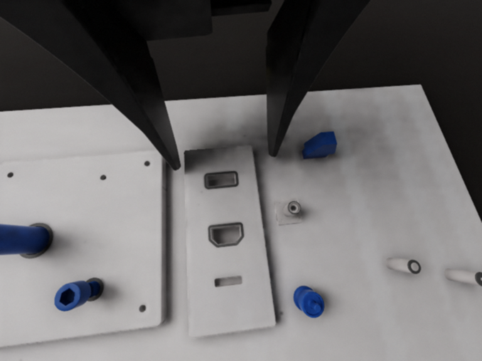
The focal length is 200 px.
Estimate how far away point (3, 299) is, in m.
0.117
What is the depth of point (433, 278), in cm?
13.5
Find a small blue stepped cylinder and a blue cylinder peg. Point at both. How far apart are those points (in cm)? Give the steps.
Small blue stepped cylinder: at (304, 297), depth ≈ 11.6 cm
Blue cylinder peg: at (17, 243), depth ≈ 10.9 cm
Gap across the image ≈ 15.9 cm
Depth gap = 11.6 − 10.9 = 0.7 cm
Total distance = √(gap across the image² + depth gap²) = √(15.9² + 0.7²) = 15.9 cm
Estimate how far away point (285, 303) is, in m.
0.128
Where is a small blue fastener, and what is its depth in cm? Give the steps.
Position in the image: (75, 290)
Opposite edges: (72, 282), (81, 305)
Span in pixels = √((81 − 72)² + (305 − 282)²) = 25 px
True span ≈ 1.3 cm
Depth = focal length × true span / span in pixels = 200 × 1.3 / 25 = 10.4 cm
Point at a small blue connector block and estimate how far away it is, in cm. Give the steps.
Position in the image: (327, 139)
Opposite edges: (304, 146), (337, 143)
Span in pixels = √((337 − 304)² + (146 − 143)²) = 33 px
True span ≈ 2.2 cm
Depth = focal length × true span / span in pixels = 200 × 2.2 / 33 = 13.3 cm
